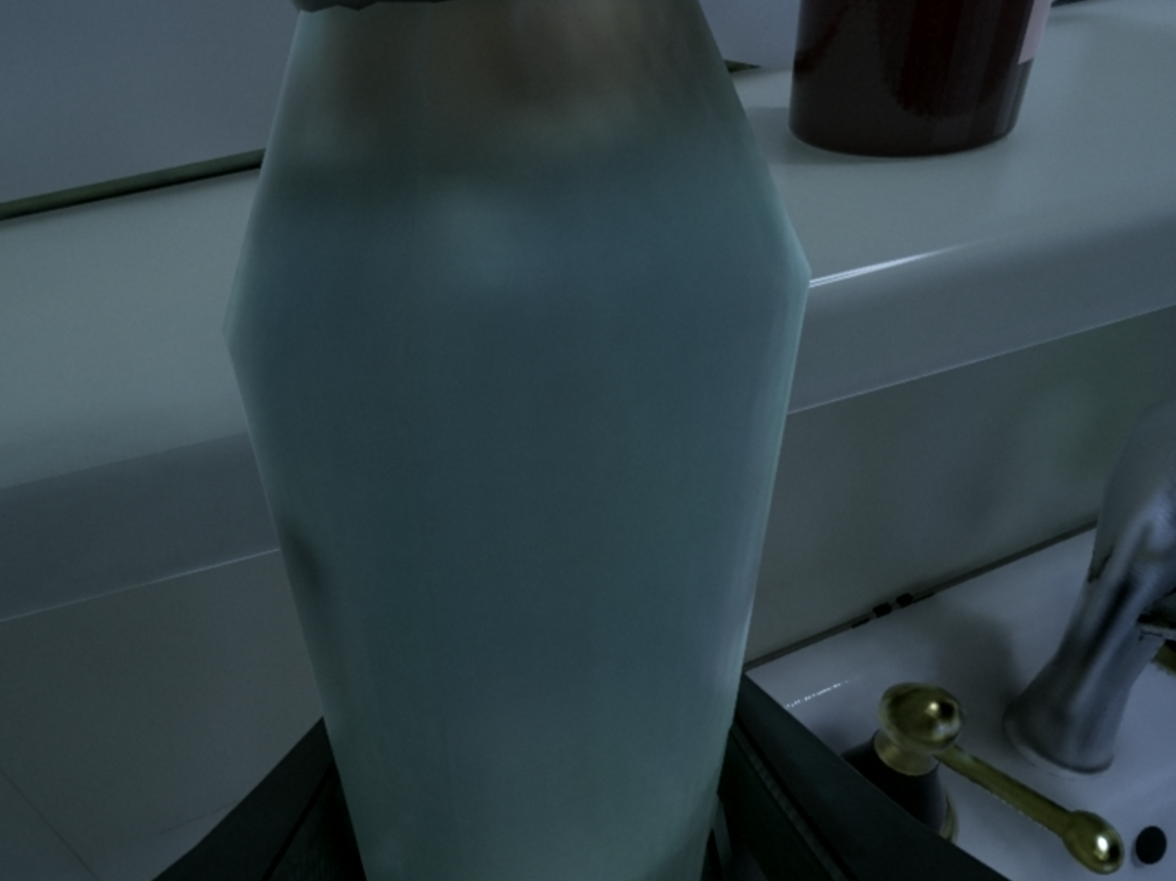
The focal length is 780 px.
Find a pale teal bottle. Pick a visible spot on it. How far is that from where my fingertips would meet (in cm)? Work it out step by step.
Where the fingertips would meet: pixel (538, 716), depth ≈ 9.5 cm
Pale teal bottle: pixel (616, 257), depth ≈ 4.1 cm
Ahead = object depth - fingertip depth = 4.1 - 9.5 = -5.4 cm
Right of the fingertips ≈ 0.2 cm
Down from the fingertips ≈ -4.2 cm
Straight-line distance = √(ahead² + right² + down²) = √((-5.4)² + 0.2² + (-4.2)²) = 6.8 cm
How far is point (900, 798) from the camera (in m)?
0.356
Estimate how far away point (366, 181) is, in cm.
4.0
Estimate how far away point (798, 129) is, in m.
0.157
